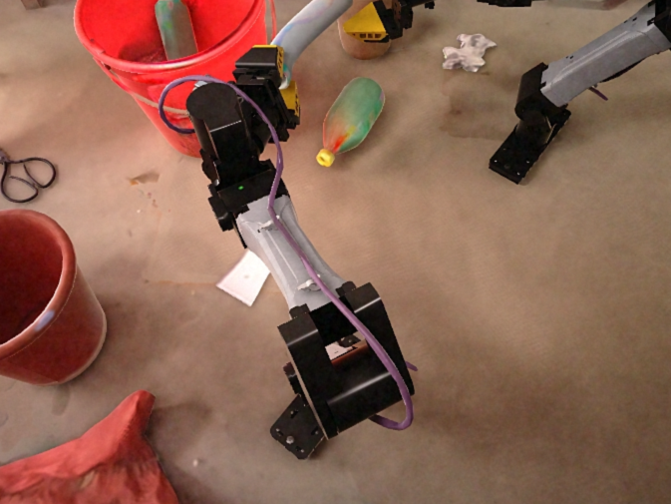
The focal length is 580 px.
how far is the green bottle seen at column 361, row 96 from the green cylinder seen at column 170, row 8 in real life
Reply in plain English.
It's about 0.378 m.
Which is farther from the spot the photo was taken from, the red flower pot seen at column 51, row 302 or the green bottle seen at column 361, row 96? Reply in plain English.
The green bottle, I'd say.
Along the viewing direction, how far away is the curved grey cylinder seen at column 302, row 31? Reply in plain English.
Roughly 0.793 m from the viewpoint.
